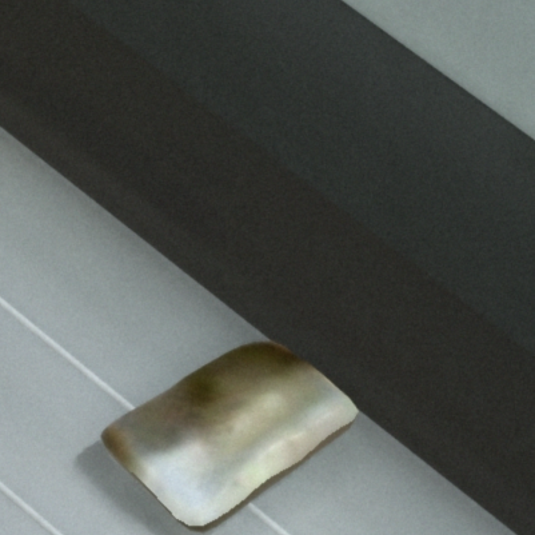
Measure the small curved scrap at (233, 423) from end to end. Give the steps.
Actual size ~ 3.0 cm
Opposite edges: (144, 489), (312, 365)
Size in pixels = sqrt((312 - 144)**2 + (489 - 365)**2) = 209 px
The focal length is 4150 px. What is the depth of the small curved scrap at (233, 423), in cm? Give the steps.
Depth = focal length * actual size / size in pixels = 4150 * 3.0 / 209 = 59.6 cm
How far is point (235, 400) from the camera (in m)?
0.575
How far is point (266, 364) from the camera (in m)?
0.579
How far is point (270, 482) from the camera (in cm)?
57.1
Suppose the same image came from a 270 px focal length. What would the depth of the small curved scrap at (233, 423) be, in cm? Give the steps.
Depth = focal length * actual size / size in pixels = 270 * 3.0 / 209 = 3.9 cm
